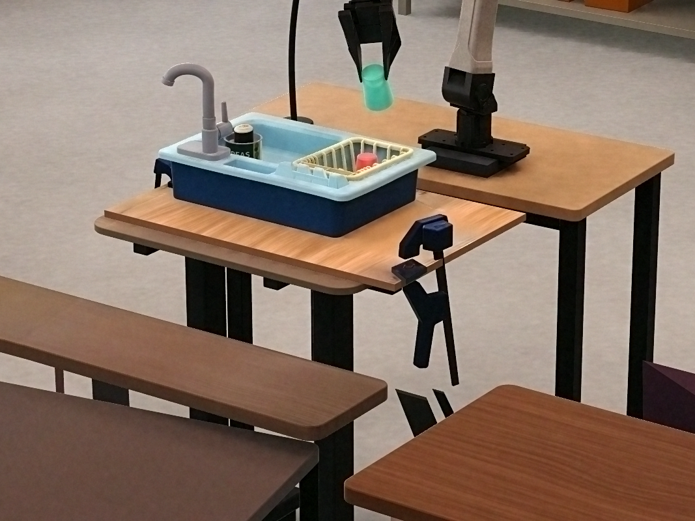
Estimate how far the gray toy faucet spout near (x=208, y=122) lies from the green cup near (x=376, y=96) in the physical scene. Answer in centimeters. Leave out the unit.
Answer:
28
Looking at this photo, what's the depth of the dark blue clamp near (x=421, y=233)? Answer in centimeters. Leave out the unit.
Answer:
408
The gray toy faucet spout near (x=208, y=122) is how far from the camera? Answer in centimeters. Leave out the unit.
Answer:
431
